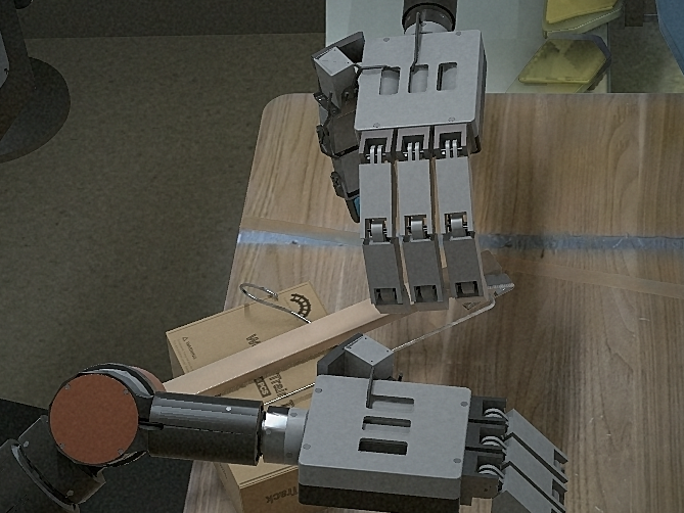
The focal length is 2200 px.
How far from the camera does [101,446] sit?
1569 millimetres

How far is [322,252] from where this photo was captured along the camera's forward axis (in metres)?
2.138

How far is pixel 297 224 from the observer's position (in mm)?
2170

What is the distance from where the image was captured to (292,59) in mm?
3702

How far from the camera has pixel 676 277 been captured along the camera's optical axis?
6.782ft

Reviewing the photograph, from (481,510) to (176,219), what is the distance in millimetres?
1630

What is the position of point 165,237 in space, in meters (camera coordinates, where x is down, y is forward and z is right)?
(-0.030, 3.431, -0.276)

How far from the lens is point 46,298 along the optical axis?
3362mm

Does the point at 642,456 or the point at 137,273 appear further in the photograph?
the point at 137,273

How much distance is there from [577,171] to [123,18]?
1725mm

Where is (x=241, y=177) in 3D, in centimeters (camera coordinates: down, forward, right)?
(-12.7, 351.0, -16.0)

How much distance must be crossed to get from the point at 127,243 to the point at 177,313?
180mm

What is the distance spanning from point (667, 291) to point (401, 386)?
0.541 m

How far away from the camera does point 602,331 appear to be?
6.655 feet

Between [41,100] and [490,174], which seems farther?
[41,100]

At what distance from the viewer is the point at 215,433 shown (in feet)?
5.080

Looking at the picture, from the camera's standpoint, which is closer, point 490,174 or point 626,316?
point 626,316
